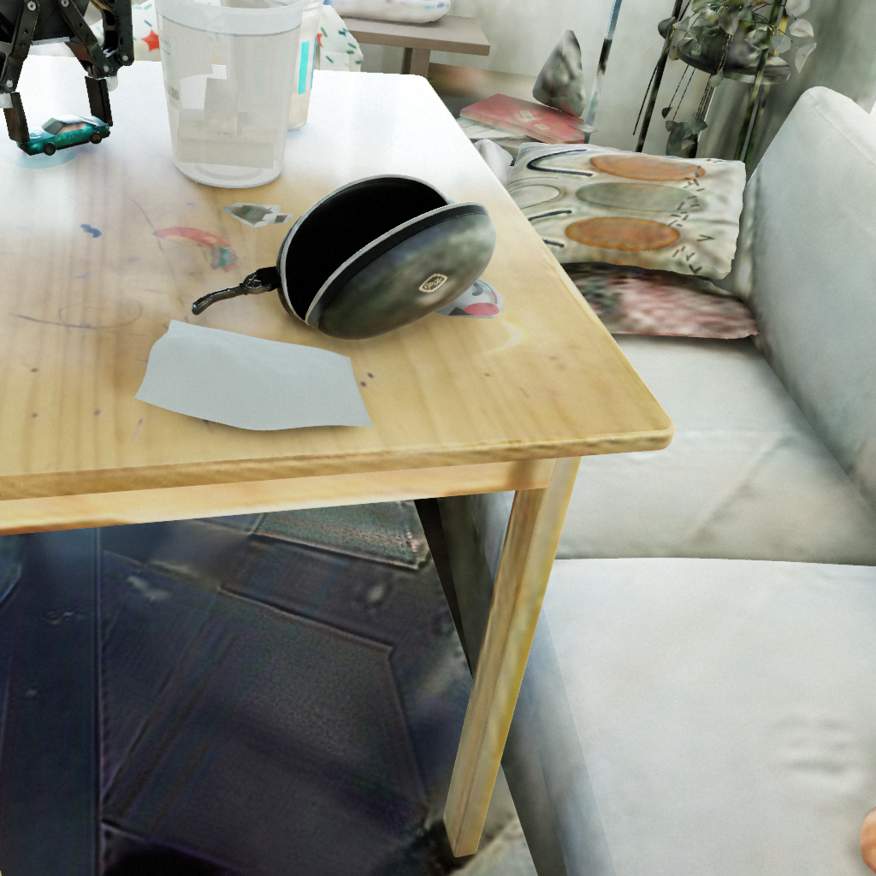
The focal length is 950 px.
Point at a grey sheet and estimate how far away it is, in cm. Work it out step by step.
Location: (289, 393)
Edges: (148, 362), (364, 404)
Size in the image = √((364 − 148)² + (404 − 362)²) = 220 px
Actual size ≈ 12.0 cm
Distance = focal length × actual size / size in the image = 950 × 12.0 / 220 = 51.8 cm
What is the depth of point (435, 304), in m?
0.609
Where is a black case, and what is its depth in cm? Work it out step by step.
Location: (322, 275)
Edges: (312, 205), (376, 336)
Size in the image = √((376 − 312)² + (336 − 205)²) = 146 px
Actual size ≈ 9.3 cm
Distance = focal length × actual size / size in the image = 950 × 9.3 / 146 = 60.5 cm
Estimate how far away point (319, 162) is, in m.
0.803
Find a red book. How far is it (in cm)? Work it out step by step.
Location: (528, 124)
Edges: (477, 102), (584, 136)
Size in the image = √((584 − 477)² + (136 − 102)²) = 112 px
Actual size ≈ 24.6 cm
Distance = focal length × actual size / size in the image = 950 × 24.6 / 112 = 208.7 cm
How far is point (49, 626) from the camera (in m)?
1.048
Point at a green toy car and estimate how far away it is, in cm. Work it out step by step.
Location: (78, 133)
Edges: (17, 145), (104, 123)
Size in the image = √((104 − 17)² + (145 − 123)²) = 90 px
Actual size ≈ 7.0 cm
Distance = focal length × actual size / size in the image = 950 × 7.0 / 90 = 73.9 cm
